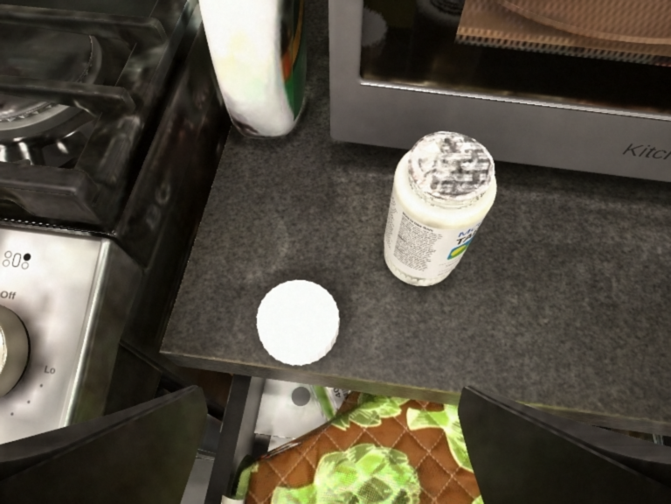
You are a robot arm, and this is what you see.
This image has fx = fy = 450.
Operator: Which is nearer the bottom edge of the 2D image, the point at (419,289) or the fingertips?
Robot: The fingertips are nearer the bottom of the 2D image than the point at (419,289).
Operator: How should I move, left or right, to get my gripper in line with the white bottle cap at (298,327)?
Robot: Left!
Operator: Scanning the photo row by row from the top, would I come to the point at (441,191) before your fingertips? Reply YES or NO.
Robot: YES.
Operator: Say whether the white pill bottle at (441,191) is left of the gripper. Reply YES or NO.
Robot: NO
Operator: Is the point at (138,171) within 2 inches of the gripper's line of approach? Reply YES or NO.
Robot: NO
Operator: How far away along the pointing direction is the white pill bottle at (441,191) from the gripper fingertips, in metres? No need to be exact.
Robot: Still 0.11 metres.
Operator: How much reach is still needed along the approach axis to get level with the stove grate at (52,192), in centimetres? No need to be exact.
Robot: 12 centimetres from the fingertips.
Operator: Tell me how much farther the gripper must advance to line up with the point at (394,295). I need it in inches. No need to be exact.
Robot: That'd be 6 inches.
